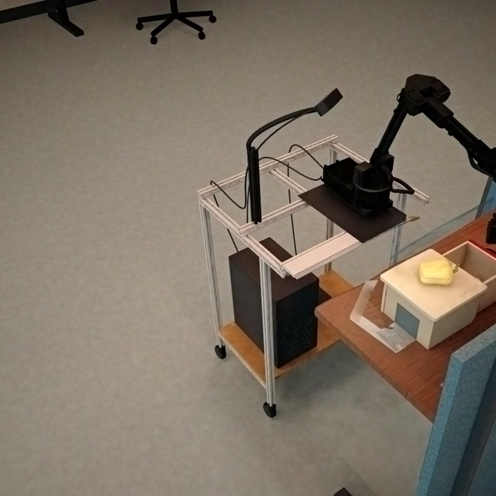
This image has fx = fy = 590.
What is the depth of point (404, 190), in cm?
146.9
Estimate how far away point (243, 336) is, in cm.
196.6
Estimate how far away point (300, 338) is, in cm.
183.2
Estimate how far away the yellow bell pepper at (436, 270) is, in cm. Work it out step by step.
Real span ≈ 6.7 cm
Endpoints: (420, 270), (454, 272)
Span in pixels = √((454 - 420)² + (272 - 270)²) = 34 px
Distance = focal length × real span / span in pixels = 590 × 6.7 / 34 = 116.3 cm
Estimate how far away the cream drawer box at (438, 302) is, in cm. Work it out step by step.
Real span ≈ 18.9 cm
Endpoints: (395, 266), (466, 325)
Span in pixels = √((466 - 395)² + (325 - 266)²) = 92 px
Distance = focal length × real span / span in pixels = 590 × 18.9 / 92 = 121.2 cm
